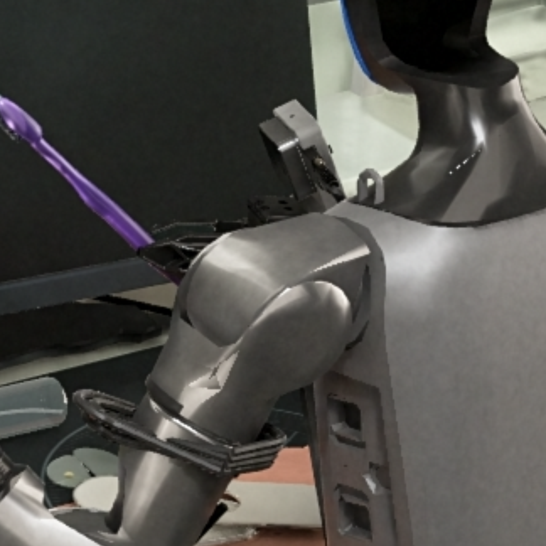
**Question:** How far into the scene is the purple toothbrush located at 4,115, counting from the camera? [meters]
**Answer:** Approx. 2.52 metres

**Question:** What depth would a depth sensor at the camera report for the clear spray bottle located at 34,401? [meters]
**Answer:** Approx. 2.86 metres

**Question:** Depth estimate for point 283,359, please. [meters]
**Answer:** Approx. 2.33 metres

